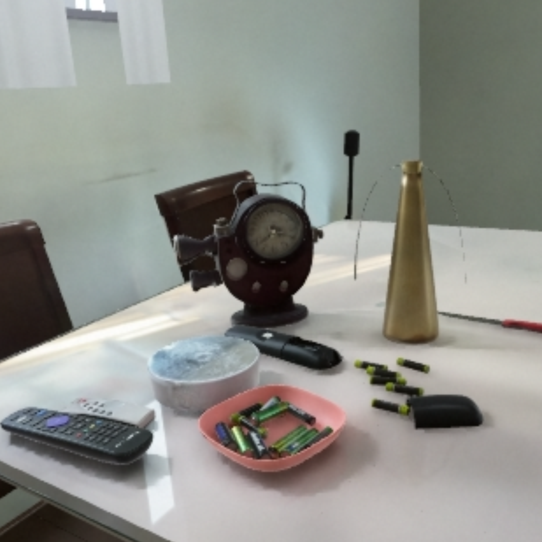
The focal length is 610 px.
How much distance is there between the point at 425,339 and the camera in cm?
85.5

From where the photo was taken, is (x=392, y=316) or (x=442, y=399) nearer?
(x=442, y=399)

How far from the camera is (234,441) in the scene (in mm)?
608

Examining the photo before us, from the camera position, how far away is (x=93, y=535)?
1.010 meters

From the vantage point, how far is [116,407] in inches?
27.63

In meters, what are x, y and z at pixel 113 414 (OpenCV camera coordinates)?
(-0.181, 0.165, 0.688)

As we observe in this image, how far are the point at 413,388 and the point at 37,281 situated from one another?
77.2 centimetres

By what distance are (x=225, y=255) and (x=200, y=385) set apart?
0.892ft

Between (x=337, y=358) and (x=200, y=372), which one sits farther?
(x=337, y=358)

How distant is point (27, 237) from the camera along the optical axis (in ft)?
3.784

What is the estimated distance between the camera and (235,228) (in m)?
0.917

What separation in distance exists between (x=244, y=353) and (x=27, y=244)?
597 millimetres

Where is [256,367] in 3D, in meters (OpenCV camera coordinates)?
(-0.018, 0.120, 0.751)

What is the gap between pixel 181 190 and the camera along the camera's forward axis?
4.790 ft

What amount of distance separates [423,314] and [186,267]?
694mm

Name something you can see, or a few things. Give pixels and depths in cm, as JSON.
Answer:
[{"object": "black remote control", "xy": [299, 349], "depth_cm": 81.7}, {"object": "black battery cover", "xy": [428, 407], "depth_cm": 65.3}, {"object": "round disc", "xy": [188, 369], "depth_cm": 73.4}, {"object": "gold cone fly fan", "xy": [413, 307], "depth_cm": 84.6}]

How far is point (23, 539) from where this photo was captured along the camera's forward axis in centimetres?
101.3

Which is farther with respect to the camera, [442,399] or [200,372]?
[200,372]
